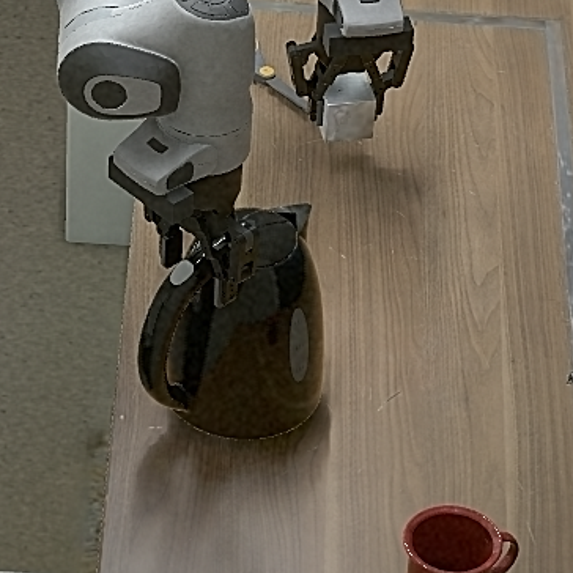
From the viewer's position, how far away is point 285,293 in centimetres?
319.1

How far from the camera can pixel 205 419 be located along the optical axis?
326.9 centimetres

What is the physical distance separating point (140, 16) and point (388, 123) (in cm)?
75.9

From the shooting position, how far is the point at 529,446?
3292mm

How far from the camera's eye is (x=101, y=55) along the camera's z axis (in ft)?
9.686

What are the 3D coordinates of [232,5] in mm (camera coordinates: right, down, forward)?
(-48, -251, 2955)

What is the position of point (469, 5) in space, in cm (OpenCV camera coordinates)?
(21.3, -32.7, 385.4)

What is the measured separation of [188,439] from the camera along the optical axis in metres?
3.273

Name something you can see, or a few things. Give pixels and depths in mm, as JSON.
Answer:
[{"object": "red cup", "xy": [439, 548], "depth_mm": 3132}]

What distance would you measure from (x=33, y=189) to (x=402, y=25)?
63.32 inches

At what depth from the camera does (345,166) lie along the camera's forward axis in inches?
142.31

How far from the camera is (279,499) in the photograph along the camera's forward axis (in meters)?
3.216

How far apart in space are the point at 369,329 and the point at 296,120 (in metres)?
0.354

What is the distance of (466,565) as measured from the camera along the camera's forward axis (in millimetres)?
3140

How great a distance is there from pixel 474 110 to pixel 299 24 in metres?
0.246
